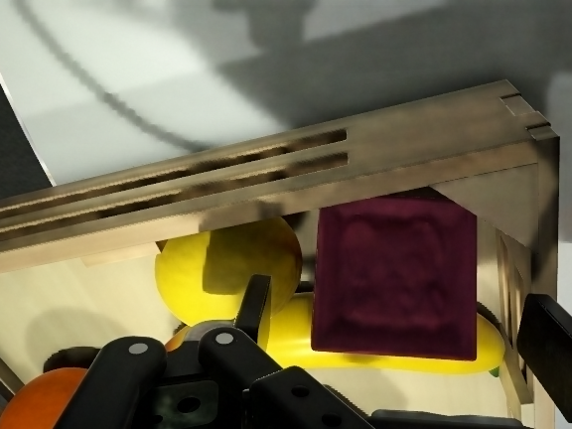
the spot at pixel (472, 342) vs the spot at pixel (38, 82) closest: spot at pixel (472, 342)
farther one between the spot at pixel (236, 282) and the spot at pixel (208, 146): spot at pixel (208, 146)
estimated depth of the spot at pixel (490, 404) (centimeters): 28
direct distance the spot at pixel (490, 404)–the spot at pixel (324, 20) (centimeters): 24
